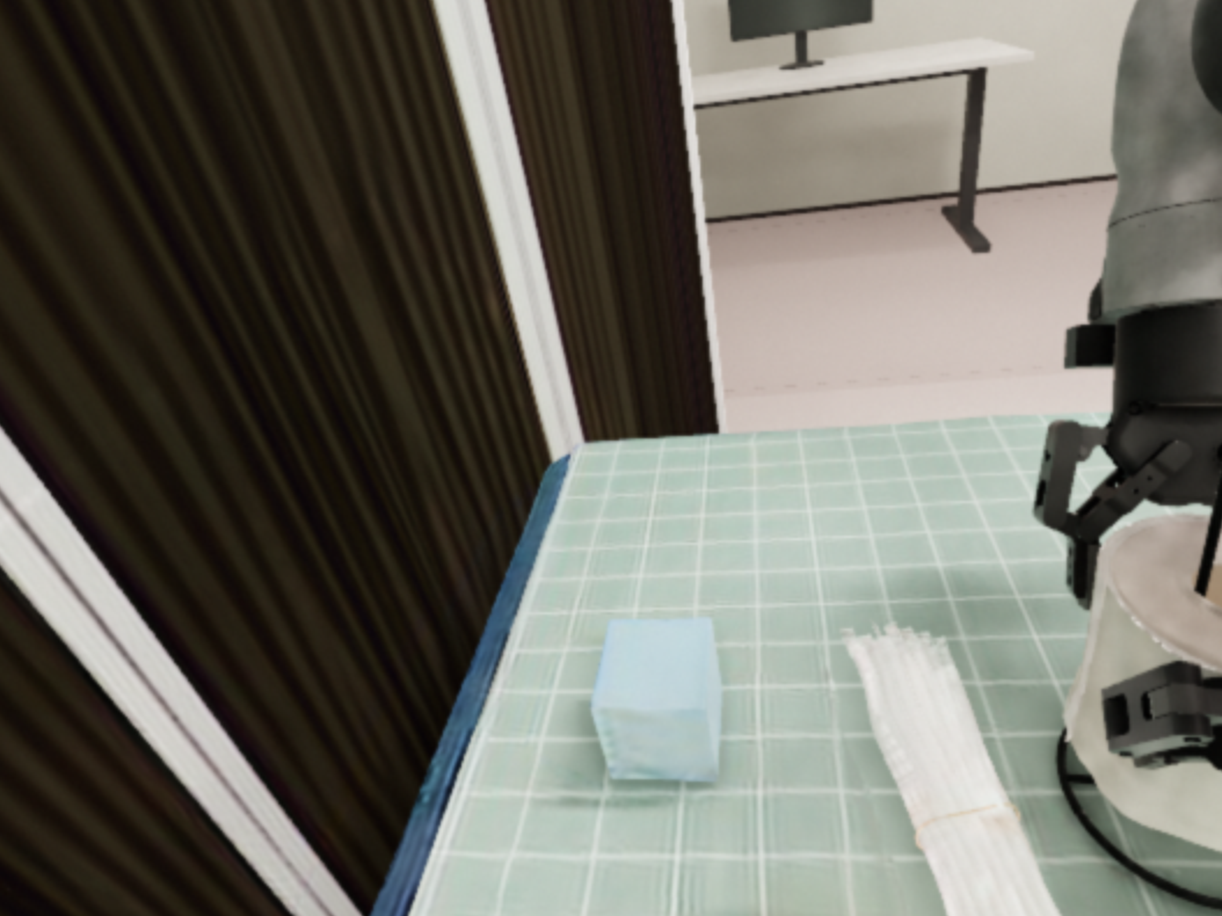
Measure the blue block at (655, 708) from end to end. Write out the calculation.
Real span ~ 9.5 cm
Endpoints: (655, 619), (655, 778)
Span in the image = 778 - 619 = 159 px
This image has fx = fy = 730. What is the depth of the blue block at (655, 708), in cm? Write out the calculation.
Depth = focal length * real span / span in the image = 730 * 9.5 / 159 = 43.6 cm
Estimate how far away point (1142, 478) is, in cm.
38.1
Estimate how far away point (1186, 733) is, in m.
0.244
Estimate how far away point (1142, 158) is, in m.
0.369
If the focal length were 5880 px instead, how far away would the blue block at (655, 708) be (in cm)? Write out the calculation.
Depth = focal length * real span / span in the image = 5880 * 9.5 / 159 = 351.3 cm
